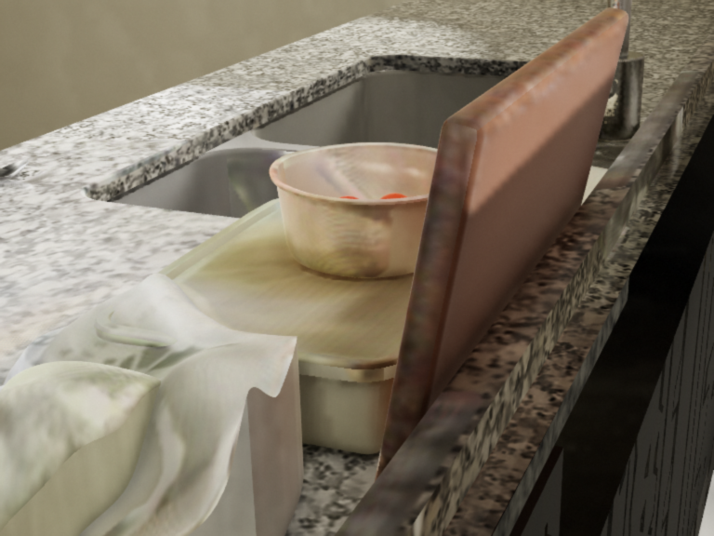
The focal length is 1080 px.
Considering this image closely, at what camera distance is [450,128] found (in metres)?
0.36

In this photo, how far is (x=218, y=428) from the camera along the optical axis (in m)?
0.41

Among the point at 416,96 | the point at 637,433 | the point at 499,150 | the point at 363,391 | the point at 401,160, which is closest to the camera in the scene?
the point at 499,150

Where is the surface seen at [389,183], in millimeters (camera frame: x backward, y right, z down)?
(-632, 19, -49)

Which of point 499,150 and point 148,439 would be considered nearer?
point 499,150

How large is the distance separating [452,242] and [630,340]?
67.2cm

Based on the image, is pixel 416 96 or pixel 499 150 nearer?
pixel 499 150

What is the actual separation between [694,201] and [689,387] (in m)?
0.27

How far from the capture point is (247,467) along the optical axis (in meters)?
0.39

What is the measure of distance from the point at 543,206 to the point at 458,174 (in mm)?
156

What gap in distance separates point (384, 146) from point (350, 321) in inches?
6.06

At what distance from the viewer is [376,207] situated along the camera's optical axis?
1.754ft

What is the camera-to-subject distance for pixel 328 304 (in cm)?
53.3

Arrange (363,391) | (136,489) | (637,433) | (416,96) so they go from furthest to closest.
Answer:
(416,96), (637,433), (363,391), (136,489)

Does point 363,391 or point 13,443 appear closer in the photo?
point 13,443

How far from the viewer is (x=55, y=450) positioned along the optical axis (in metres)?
0.39

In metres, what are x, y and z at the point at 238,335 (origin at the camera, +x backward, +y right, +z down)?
(-0.470, -0.052, 0.029)

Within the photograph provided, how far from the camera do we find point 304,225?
55.5 cm

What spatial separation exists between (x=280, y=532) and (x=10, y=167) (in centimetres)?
60.6

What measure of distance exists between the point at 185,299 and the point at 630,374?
53.1 centimetres

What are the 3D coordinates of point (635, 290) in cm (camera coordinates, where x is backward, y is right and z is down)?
(-111.2, 28.8, 2.4)

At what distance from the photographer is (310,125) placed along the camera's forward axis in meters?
1.29

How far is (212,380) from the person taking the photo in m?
0.43
